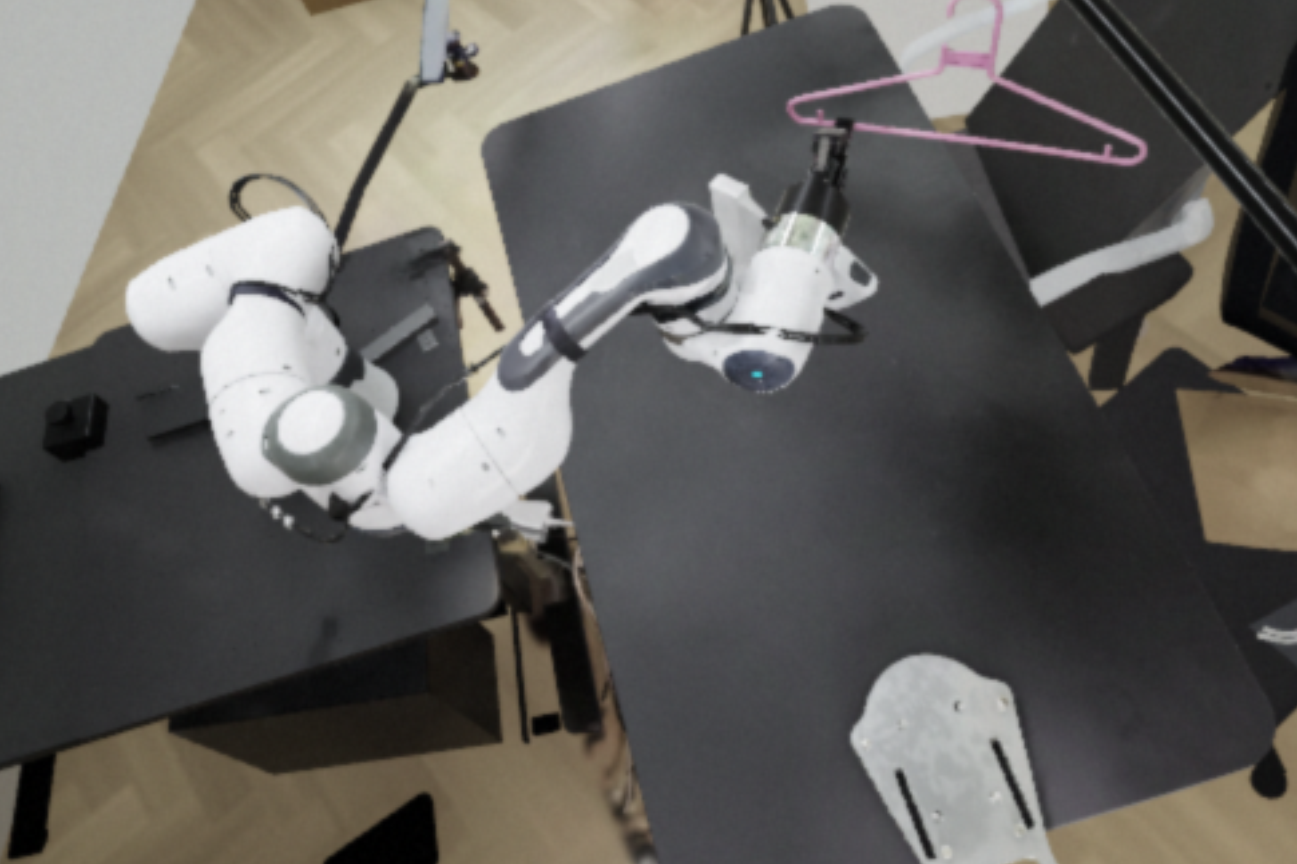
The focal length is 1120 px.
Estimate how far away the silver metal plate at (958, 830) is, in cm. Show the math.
Real size ≈ 16.0 cm
Edge pixels: (888, 808), (1029, 770)
Apparent size = √((1029 − 888)² + (808 − 770)²) = 146 px
Depth = focal length × real size ÷ apparent size = 1120 × 16.0 ÷ 146 = 122.7 cm
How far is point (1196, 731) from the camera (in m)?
1.232
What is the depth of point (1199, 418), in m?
1.715
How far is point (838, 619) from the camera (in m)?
1.381
